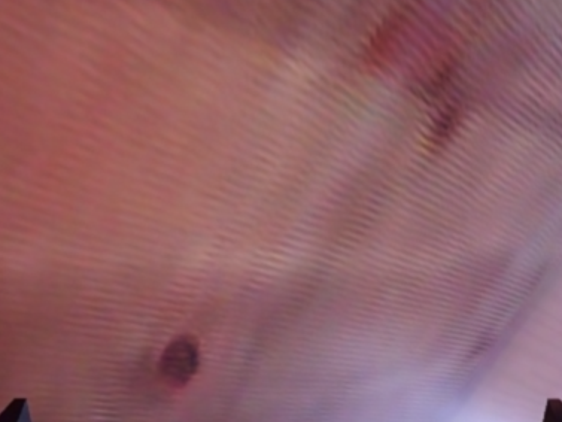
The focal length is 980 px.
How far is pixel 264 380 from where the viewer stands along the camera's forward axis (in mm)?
250

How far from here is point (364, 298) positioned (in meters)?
0.278

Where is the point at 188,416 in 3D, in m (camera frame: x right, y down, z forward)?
(-0.021, 0.048, 0.228)

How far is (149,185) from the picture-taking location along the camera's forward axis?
185 millimetres

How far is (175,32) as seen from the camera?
0.174m

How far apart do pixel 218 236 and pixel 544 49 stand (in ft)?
0.500

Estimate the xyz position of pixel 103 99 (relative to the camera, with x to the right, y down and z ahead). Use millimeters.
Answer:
(-30, -19, 167)

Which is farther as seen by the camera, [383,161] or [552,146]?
[552,146]

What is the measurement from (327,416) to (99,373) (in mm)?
109

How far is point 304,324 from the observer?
255 mm

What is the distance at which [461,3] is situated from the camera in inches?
10.04

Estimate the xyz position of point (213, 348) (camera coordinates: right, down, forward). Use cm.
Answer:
(-1.5, 3.1, 22.5)

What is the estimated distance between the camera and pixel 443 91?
10.50 inches

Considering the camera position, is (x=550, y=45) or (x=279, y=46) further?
(x=550, y=45)

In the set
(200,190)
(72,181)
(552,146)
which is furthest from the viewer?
(552,146)

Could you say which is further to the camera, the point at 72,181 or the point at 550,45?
the point at 550,45

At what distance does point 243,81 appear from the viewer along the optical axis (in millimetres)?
195

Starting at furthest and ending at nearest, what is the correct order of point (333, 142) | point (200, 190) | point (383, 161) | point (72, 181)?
point (383, 161), point (333, 142), point (200, 190), point (72, 181)

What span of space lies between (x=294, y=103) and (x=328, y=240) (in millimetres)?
48

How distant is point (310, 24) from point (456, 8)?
0.210 feet

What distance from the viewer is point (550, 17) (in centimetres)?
30.5

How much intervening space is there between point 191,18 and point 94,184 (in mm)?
35

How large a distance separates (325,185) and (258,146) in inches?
1.31
